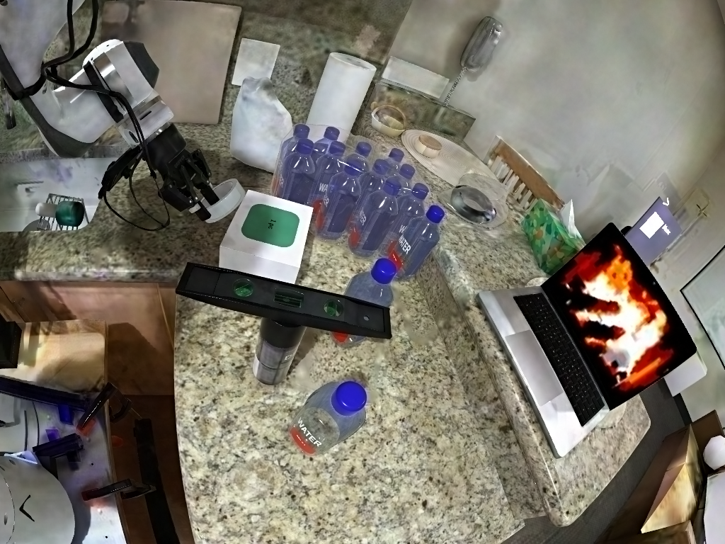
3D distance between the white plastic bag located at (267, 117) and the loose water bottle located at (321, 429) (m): 0.607
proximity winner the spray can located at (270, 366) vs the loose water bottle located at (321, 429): loose water bottle
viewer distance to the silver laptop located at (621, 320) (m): 0.472
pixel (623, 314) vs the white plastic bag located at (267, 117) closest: pixel (623, 314)
